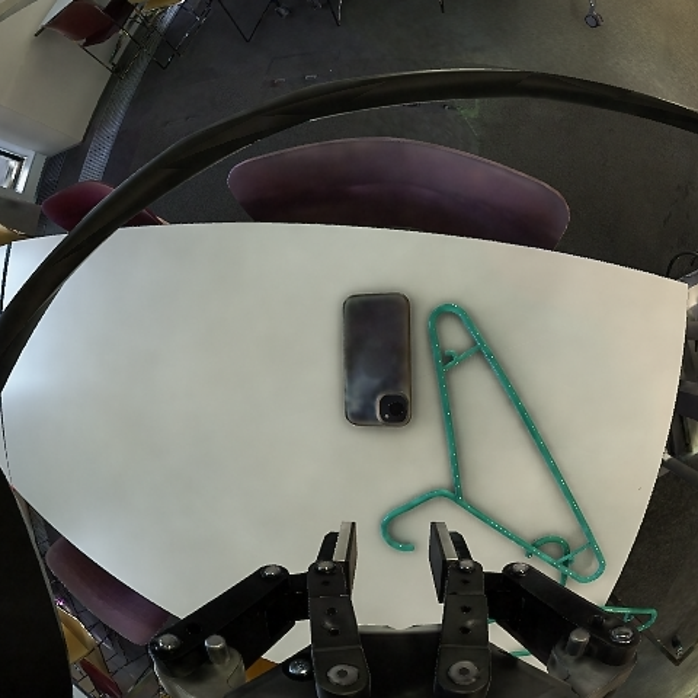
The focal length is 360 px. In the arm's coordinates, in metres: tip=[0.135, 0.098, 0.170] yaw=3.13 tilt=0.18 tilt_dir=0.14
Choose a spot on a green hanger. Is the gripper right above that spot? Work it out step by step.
Green hanger: at (495, 364)
Spot straight below the gripper: (427, 421)
Gap right in the image: about 0.075 m
Gap up in the image: about 0.067 m
Image right, in the arm's axes = (cos(yaw), sin(yaw)) = (cos(3.13), sin(3.13)) = (-1.000, 0.012)
Image up, in the arm's axes = (-sin(yaw), cos(yaw)) = (-0.012, -1.000)
Move = gap right * image right + gap up * image up = 0.075 * (-1.000, 0.012) + 0.067 * (-0.012, -1.000) = (-0.076, -0.066) m
Goal = tip + move = (0.135, 0.098) + (-0.076, -0.066) = (0.059, 0.032) m
Distance to move = sqrt((-0.076)^2 + (-0.066)^2) = 0.101 m
Lined up (within 0.02 m)? 0.101 >= 0.02, so no
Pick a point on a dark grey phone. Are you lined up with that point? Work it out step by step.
Dark grey phone: at (384, 378)
Spot straight below the gripper: (427, 421)
Gap right in the image: about -0.049 m
Gap up in the image: about 0.049 m
Image right, in the arm's axes = (cos(yaw), sin(yaw)) = (cos(3.13), sin(3.13)) = (-1.000, 0.012)
Image up, in the arm's axes = (-sin(yaw), cos(yaw)) = (-0.012, -1.000)
Move = gap right * image right + gap up * image up = -0.049 * (-1.000, 0.012) + 0.049 * (-0.012, -1.000) = (0.048, -0.050) m
Goal = tip + move = (0.135, 0.098) + (0.048, -0.050) = (0.183, 0.048) m
Distance to move = sqrt(0.048^2 + (-0.050)^2) = 0.069 m
Lined up (within 0.02 m)? 0.069 >= 0.02, so no
